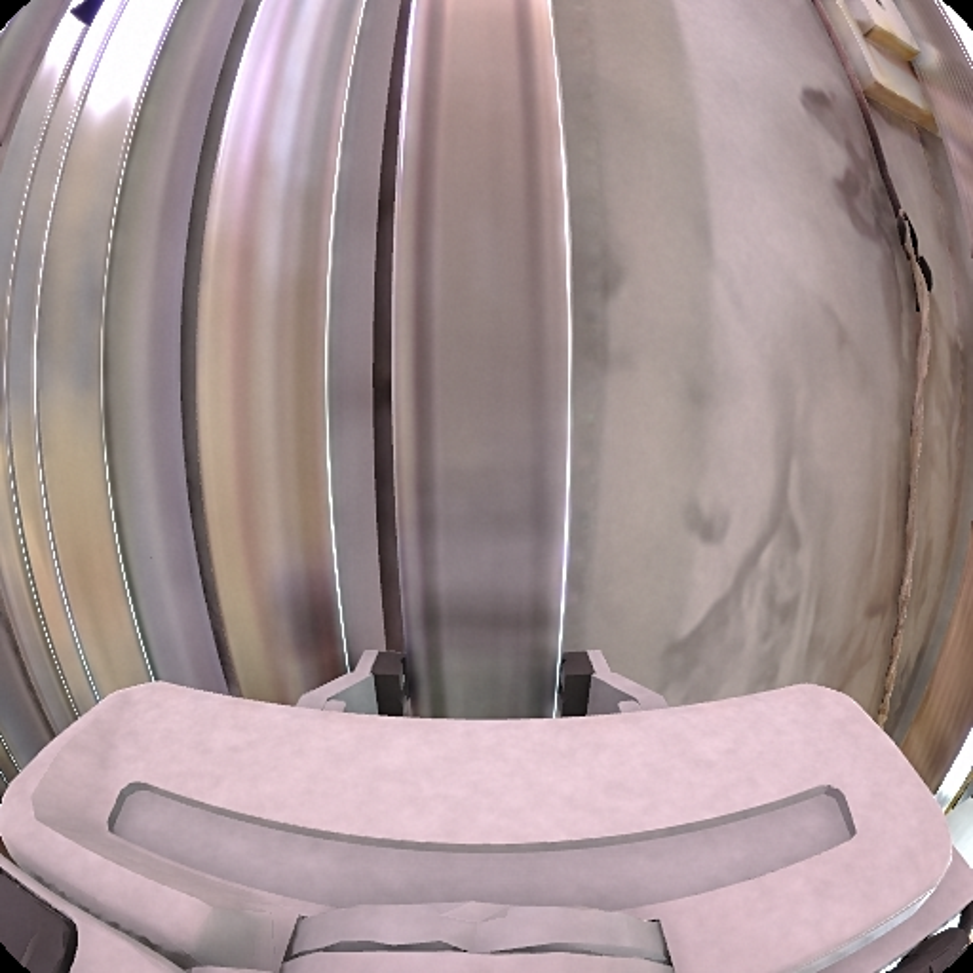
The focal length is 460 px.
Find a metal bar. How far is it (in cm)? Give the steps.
Location: (493, 369)
Endpoints: (391, 360), (573, 360)
Span in pixels = 573 - 391 = 182 px
True span ≈ 5.0 cm
Depth = focal length * true span / span in pixels = 460 * 5.0 / 182 = 12.6 cm
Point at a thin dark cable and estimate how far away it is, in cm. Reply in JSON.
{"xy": [884, 173], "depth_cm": 14.1}
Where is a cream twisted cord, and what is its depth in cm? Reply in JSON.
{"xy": [922, 362], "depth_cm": 15.5}
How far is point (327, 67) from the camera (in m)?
0.102
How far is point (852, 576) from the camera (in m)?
0.186
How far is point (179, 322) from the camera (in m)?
0.164
